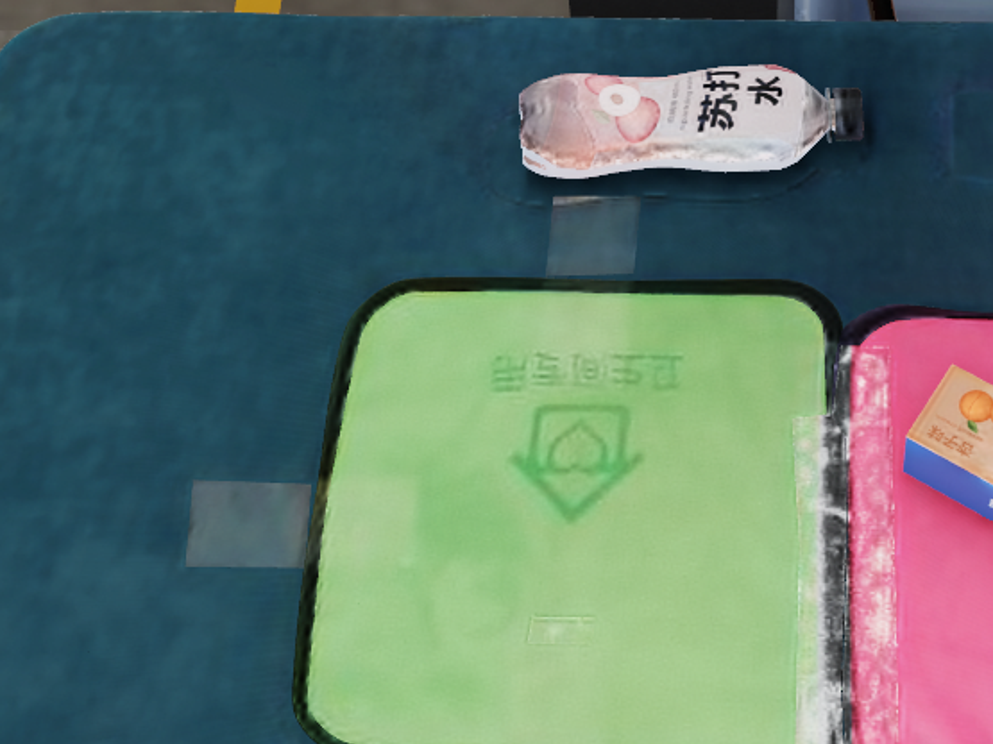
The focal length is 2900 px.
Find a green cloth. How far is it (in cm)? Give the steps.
Location: (671, 621)
Edge pixels: (187, 534), (845, 534)
Apparent span = 845 - 187 = 658 px
Real span ≈ 36.9 cm
Depth = focal length × real span / apparent span = 2900 × 36.9 / 658 = 162.6 cm
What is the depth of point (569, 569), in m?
1.605
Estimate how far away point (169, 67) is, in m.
1.810
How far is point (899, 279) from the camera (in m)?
1.708
